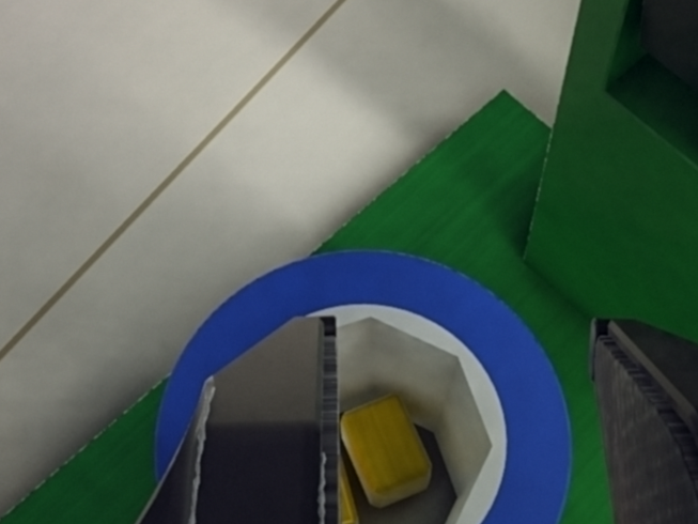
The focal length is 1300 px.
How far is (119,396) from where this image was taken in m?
0.217

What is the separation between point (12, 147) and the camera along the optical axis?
23.7 centimetres

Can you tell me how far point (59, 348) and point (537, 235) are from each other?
0.083m

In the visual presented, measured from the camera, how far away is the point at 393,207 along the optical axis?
0.708 feet

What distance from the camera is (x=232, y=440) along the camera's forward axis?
0.249 ft

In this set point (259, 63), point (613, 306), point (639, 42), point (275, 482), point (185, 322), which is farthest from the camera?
point (259, 63)

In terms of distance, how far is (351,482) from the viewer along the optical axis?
0.162 m

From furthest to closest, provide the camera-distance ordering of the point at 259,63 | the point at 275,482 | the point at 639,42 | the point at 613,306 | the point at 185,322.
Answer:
the point at 259,63 > the point at 185,322 > the point at 613,306 > the point at 639,42 > the point at 275,482

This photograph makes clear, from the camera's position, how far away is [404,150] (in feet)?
0.770

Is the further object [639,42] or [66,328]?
[66,328]

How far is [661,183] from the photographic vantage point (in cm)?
16.0

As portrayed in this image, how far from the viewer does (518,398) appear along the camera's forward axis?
0.468 ft

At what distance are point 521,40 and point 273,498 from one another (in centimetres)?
18.4

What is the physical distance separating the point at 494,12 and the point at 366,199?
0.047 metres

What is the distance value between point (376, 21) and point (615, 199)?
88 millimetres

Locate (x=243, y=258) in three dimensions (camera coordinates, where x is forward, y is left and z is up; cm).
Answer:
(22.7, 1.8, 0.1)

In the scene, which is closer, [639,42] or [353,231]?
[639,42]

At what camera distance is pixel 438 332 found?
14.6cm

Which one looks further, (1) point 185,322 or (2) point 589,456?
(1) point 185,322

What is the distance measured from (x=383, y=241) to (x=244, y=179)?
0.110 feet

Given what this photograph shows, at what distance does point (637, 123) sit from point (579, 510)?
2.59 inches

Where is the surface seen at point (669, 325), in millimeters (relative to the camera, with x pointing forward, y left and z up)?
(185, -45, -9)

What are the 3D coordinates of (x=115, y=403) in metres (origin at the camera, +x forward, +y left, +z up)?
(0.216, 0.038, -0.023)
